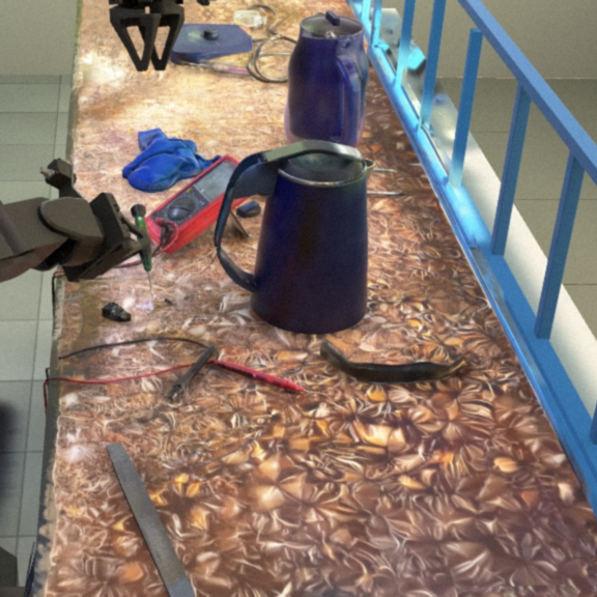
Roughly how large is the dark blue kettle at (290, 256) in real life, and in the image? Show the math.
Physical size ~ 25.3 cm
Edges: (287, 330), (297, 142)
Size in pixels = sqrt((297 - 287)**2 + (330 - 142)**2) = 188 px
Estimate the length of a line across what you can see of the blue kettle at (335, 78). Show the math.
Physical size ~ 13.6 cm
Edges: (288, 75), (367, 81)
Size in pixels = sqrt((367 - 288)**2 + (81 - 75)**2) = 79 px
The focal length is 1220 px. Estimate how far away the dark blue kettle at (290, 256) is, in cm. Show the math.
Depth = focal length * physical size / size in pixels = 1220 * 25.3 / 188 = 164.2 cm
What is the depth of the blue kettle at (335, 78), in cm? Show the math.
Depth = focal length * physical size / size in pixels = 1220 * 13.6 / 79 = 210.0 cm
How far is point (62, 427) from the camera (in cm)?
144.2
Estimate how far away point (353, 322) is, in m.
1.655
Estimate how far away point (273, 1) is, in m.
2.836
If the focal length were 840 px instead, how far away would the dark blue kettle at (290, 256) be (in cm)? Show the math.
Depth = focal length * physical size / size in pixels = 840 * 25.3 / 188 = 113.0 cm
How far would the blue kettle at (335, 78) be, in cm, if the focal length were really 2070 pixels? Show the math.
Depth = focal length * physical size / size in pixels = 2070 * 13.6 / 79 = 356.4 cm
